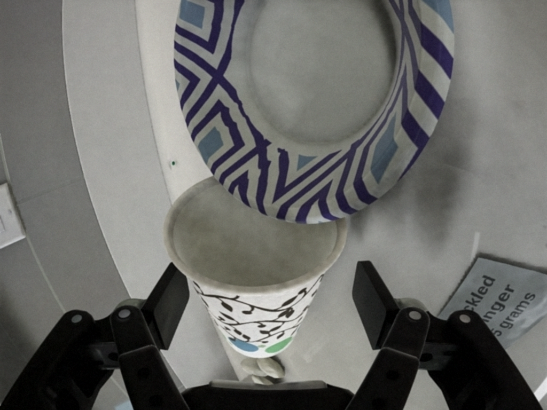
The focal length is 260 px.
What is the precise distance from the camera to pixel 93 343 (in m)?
0.065

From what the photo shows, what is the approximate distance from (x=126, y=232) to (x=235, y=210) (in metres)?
0.210

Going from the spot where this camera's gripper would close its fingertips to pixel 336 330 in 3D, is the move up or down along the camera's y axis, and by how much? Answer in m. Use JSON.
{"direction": "down", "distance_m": 0.062}

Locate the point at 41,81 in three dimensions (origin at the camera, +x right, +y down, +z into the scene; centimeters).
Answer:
(-28.1, -15.0, 20.5)

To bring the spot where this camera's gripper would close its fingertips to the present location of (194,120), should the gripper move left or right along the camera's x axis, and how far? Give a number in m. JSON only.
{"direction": "left", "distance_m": 0.046}

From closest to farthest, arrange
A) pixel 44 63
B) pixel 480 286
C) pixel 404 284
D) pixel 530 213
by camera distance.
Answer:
pixel 530 213 < pixel 480 286 < pixel 404 284 < pixel 44 63

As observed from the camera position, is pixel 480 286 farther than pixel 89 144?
No

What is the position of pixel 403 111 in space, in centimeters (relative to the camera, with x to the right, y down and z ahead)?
(3.7, -2.7, 6.5)

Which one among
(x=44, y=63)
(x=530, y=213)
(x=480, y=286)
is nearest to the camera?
(x=530, y=213)

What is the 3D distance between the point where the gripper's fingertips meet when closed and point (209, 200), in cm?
5.5

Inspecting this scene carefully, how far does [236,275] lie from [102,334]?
0.431 feet

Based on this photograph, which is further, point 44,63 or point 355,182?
point 44,63

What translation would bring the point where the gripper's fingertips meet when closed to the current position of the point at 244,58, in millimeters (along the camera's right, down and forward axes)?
(-17, -122, 17)

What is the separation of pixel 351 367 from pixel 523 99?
20.9cm

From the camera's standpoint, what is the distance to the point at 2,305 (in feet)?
0.622

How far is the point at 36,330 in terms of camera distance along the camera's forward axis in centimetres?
22.3

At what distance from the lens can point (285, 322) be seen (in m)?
0.127

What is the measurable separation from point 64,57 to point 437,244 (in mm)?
389

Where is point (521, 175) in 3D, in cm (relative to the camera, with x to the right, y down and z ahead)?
(9.2, -1.1, 6.7)

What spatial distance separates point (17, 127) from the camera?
0.196 metres

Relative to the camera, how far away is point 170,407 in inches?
1.60

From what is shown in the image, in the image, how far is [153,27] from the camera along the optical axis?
0.228 meters

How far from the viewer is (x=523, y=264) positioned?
73mm

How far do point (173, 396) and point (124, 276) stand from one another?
1.032 ft

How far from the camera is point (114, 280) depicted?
306 millimetres

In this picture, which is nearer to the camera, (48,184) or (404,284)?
(404,284)

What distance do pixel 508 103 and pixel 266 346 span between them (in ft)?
0.578
